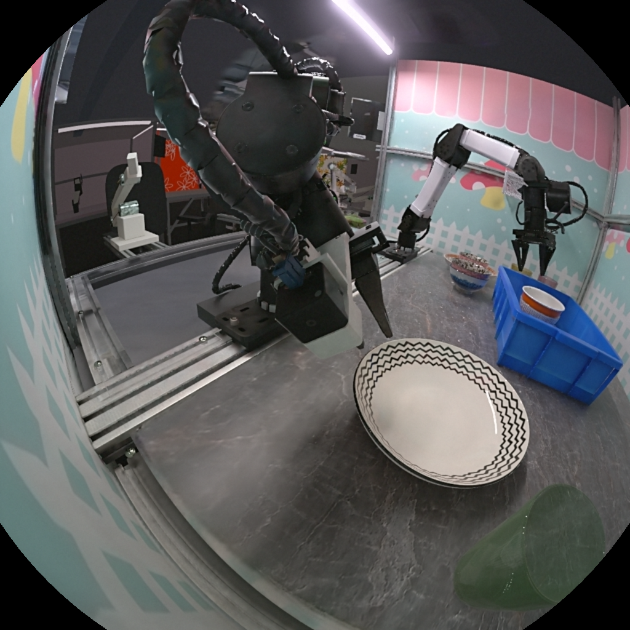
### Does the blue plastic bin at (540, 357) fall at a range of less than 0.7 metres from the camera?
Yes

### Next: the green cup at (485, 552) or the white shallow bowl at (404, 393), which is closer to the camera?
green cup

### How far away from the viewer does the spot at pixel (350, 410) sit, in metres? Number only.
0.260

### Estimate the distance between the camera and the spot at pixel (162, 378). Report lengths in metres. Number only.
0.270

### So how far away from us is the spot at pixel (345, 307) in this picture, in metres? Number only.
0.145

